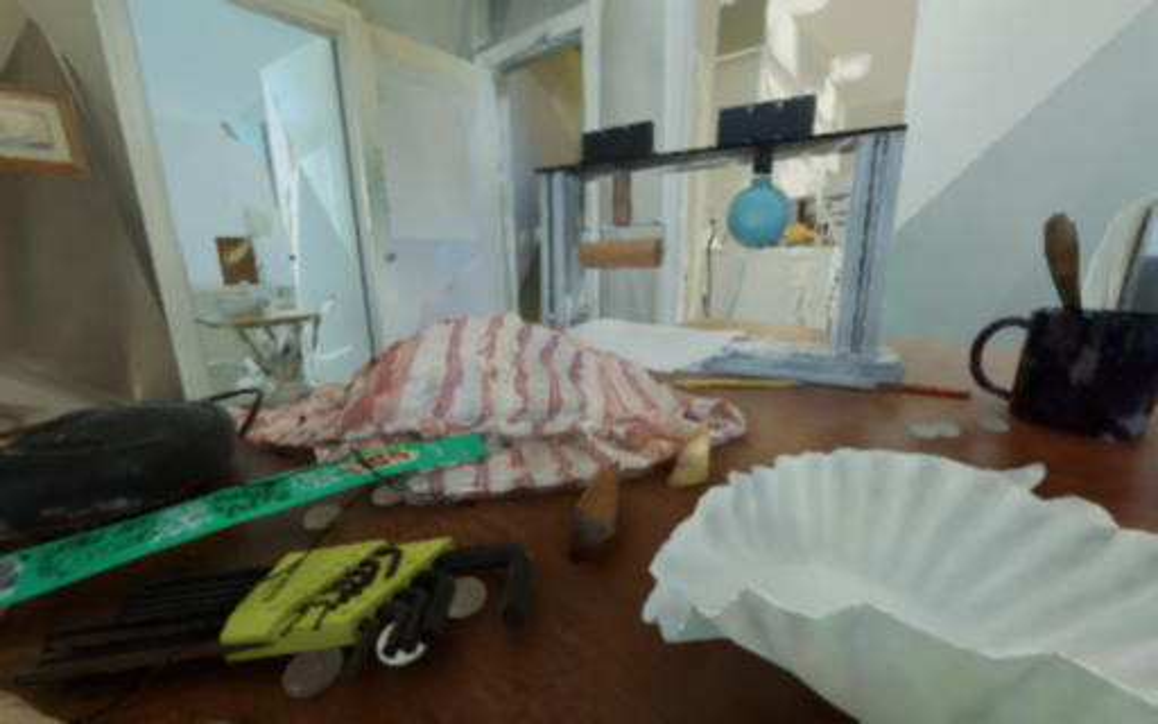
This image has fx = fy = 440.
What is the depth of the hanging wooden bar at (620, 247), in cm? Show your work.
Real size ≈ 11.9 cm
Edge pixels: (581, 251), (664, 243)
Size in pixels = sqrt((664 - 581)^2 + (251 - 243)^2) = 83 px
Distance from the camera = focal length * real size / size in pixels = 440 * 11.9 / 83 = 63.1 cm
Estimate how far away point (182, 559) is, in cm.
22.4
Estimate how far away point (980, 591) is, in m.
0.18
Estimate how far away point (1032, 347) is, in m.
0.38
